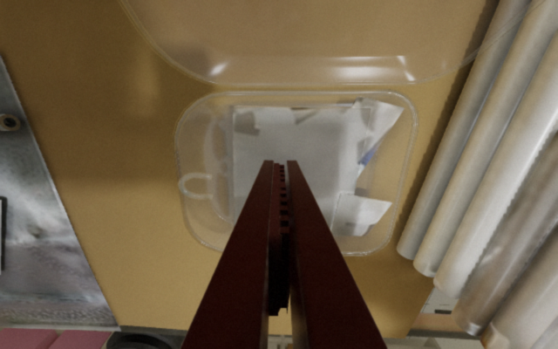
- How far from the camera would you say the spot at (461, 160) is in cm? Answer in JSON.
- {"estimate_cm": 11.3}
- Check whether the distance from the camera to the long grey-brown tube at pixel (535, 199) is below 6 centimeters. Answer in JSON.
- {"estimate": false}
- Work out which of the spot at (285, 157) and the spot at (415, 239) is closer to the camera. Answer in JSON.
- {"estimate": "spot at (285, 157)"}
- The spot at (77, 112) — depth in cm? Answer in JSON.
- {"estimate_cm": 12.3}
